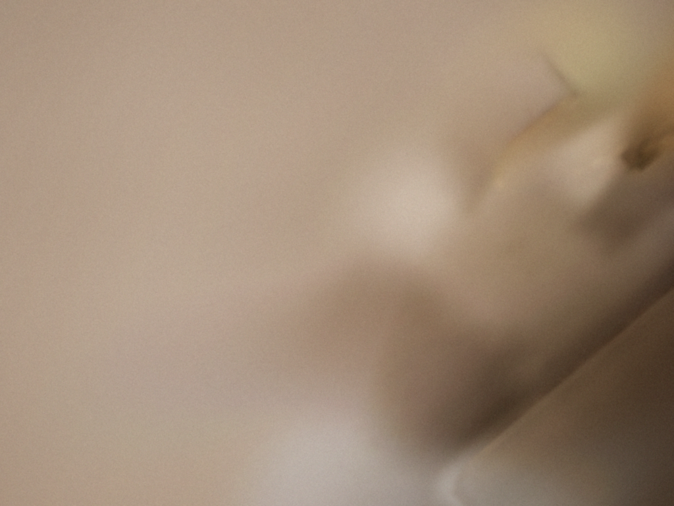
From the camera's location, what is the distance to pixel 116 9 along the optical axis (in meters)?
1.32

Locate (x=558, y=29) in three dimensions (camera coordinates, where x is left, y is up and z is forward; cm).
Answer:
(-14.4, 14.5, 138.6)

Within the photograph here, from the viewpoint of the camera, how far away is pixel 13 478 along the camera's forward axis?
1401mm

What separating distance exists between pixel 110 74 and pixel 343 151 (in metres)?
0.16

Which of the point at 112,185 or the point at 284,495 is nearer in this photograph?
the point at 112,185

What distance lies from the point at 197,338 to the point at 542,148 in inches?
10.20

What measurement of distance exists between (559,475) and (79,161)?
15.92 inches

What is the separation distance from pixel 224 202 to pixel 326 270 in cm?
8.3

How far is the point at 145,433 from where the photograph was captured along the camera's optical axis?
1411mm

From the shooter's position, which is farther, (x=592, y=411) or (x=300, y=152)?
(x=592, y=411)

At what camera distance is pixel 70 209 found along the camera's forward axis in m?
1.35

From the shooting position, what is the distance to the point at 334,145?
1.38 m

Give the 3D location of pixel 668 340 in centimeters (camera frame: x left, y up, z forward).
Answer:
(-22.8, -6.0, 146.9)

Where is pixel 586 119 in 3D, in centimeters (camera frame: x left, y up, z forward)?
(-16.4, 8.8, 140.8)

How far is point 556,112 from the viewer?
4.601 feet

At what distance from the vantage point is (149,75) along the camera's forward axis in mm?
1340

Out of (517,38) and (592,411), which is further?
(592,411)

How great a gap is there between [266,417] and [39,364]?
0.16 meters

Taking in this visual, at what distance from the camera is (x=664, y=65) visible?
4.620 ft

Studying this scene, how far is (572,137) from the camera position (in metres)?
1.41

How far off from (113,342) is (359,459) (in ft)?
0.62
